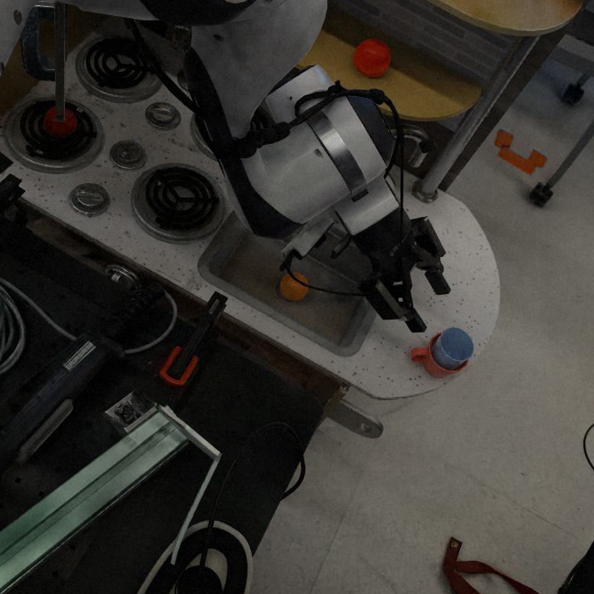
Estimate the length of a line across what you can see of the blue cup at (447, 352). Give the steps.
Actual span ≈ 5.7 cm
Endpoints: (437, 363), (467, 333)
Apparent span = sqrt((467 - 437)^2 + (363 - 333)^2) = 42 px
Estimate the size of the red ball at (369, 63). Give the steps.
Actual span ≈ 4.7 cm
Endpoints: (365, 76), (377, 40)
Apparent span = sqrt((377 - 365)^2 + (76 - 40)^2) = 38 px
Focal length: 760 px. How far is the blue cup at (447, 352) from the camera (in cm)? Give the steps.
Distance from the camera = focal length * actual span / apparent span = 760 * 5.7 / 42 = 103.1 cm
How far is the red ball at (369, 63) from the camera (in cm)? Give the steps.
Distance from the camera = focal length * actual span / apparent span = 760 * 4.7 / 38 = 94.0 cm
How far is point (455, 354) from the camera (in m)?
1.050
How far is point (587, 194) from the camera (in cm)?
215.3
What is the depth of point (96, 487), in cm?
68.9
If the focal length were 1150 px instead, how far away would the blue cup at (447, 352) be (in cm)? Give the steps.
Distance from the camera = focal length * actual span / apparent span = 1150 * 5.7 / 42 = 156.1 cm
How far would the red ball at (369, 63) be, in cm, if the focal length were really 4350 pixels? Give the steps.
Distance from the camera = focal length * actual span / apparent span = 4350 * 4.7 / 38 = 538.0 cm
